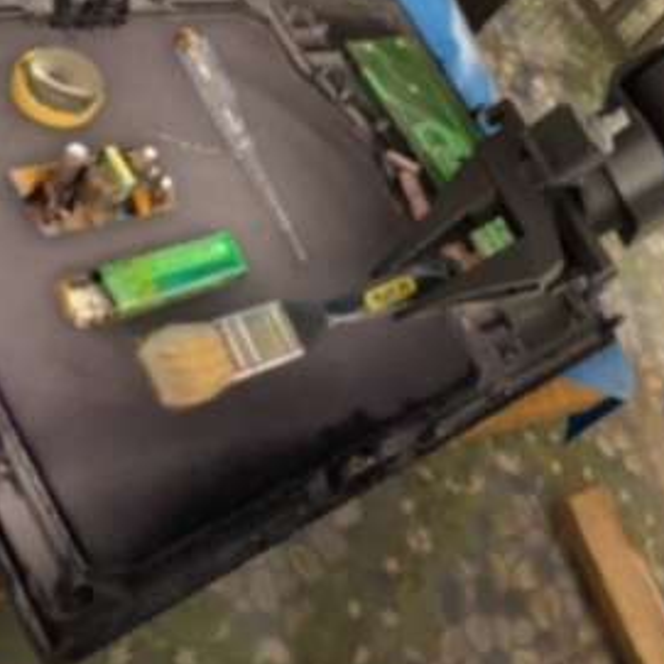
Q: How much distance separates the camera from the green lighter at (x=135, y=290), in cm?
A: 41.3 cm.
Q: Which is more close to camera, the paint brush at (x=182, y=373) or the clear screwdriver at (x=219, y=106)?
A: The paint brush.
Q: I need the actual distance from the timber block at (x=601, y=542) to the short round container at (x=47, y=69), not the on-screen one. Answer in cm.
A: 116.4 cm.
